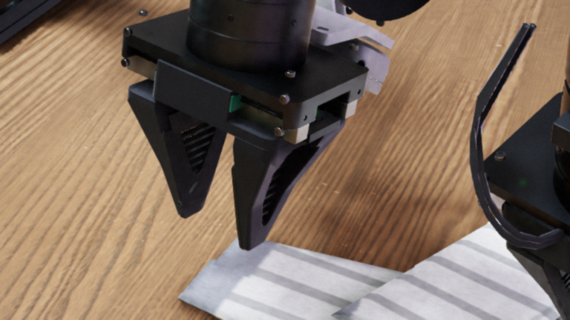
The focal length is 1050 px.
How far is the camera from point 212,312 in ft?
1.769

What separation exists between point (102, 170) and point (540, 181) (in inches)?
12.39

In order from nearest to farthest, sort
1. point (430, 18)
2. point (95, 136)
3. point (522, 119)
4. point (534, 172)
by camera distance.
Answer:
1. point (534, 172)
2. point (95, 136)
3. point (522, 119)
4. point (430, 18)

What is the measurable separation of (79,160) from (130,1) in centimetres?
24.6

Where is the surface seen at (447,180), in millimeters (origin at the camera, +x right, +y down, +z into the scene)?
(105, 13, 676)

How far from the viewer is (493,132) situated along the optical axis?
2.414ft

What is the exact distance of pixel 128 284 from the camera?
55.7cm

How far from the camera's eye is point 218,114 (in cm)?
46.7

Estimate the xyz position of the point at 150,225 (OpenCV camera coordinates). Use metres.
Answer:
(-0.078, 0.038, 0.604)

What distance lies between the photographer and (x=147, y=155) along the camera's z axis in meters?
0.666

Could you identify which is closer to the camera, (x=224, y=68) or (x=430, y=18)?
(x=224, y=68)

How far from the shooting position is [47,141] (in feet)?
2.195

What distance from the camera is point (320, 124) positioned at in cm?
47.9

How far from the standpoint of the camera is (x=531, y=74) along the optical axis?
2.688 feet

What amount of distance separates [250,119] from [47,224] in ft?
0.598

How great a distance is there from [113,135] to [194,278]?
159 mm

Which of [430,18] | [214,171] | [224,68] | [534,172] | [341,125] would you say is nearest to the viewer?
[534,172]

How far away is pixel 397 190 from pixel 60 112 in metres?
0.230

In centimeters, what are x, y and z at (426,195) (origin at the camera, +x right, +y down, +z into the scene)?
(8.9, 2.3, 65.8)

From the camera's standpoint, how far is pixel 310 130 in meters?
0.472

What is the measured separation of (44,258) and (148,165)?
0.362 feet

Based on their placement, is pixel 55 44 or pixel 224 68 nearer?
pixel 224 68

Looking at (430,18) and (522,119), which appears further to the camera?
(430,18)
